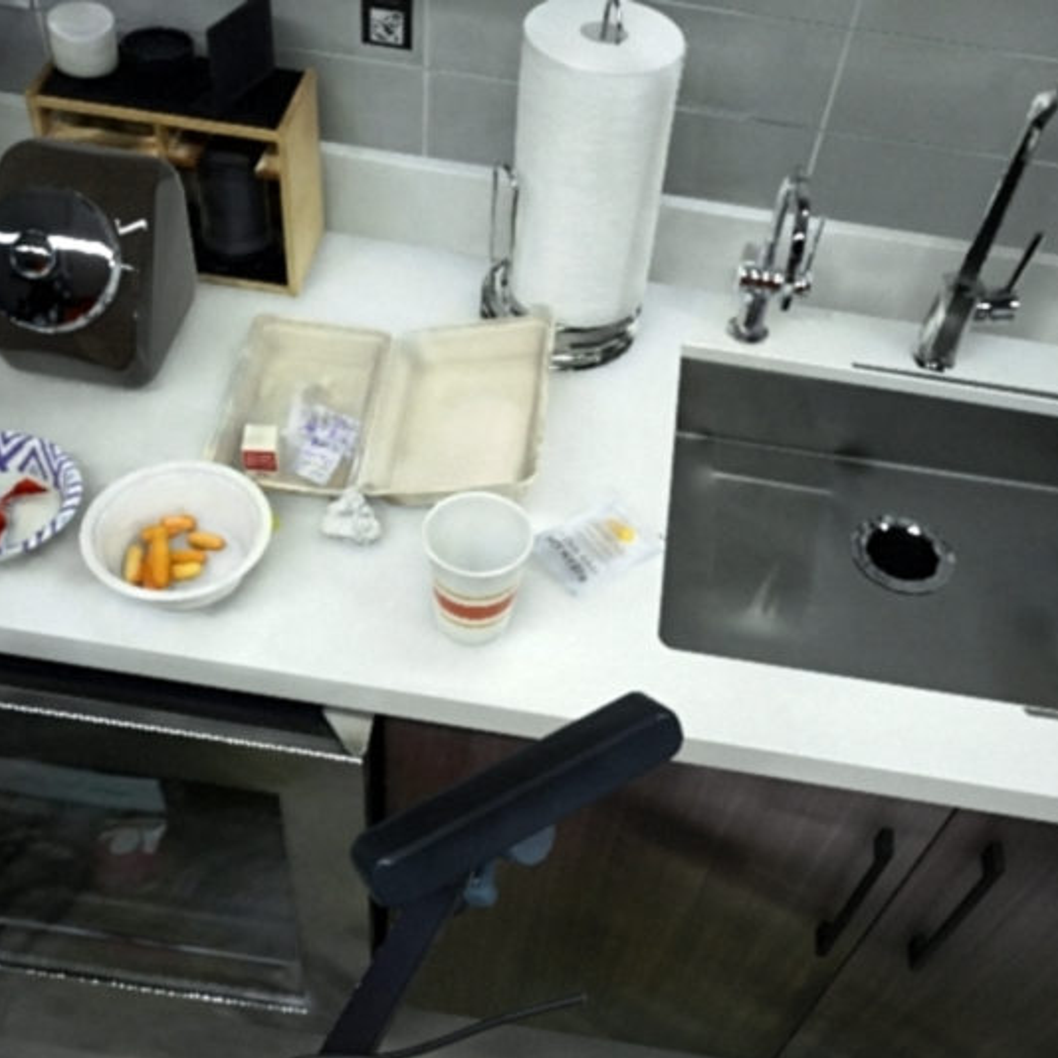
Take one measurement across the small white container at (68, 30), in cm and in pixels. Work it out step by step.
Physical span ≈ 6.1 cm
Edge pixels: (51, 42), (116, 36)
Span in the image = √((116 - 51)² + (42 - 36)²) = 65 px
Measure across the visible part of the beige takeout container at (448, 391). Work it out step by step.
Physical span ≈ 31.0 cm
Edge pixels: (218, 409), (544, 411)
Span in the image = √((544 - 218)² + (411 - 409)²) = 326 px
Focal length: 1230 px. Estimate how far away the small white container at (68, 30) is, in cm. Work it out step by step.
Distance = focal length × physical span / span in the image = 1230 × 6.1 / 65 = 115.4 cm
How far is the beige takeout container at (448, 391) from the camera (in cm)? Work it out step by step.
Distance = focal length × physical span / span in the image = 1230 × 31.0 / 326 = 117.0 cm
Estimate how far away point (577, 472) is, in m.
1.193
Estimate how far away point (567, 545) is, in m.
1.126
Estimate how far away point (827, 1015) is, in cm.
142.5
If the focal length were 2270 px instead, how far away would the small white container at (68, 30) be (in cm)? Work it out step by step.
Distance = focal length × physical span / span in the image = 2270 × 6.1 / 65 = 213.0 cm
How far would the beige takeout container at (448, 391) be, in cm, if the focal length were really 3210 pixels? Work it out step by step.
Distance = focal length × physical span / span in the image = 3210 × 31.0 / 326 = 305.2 cm
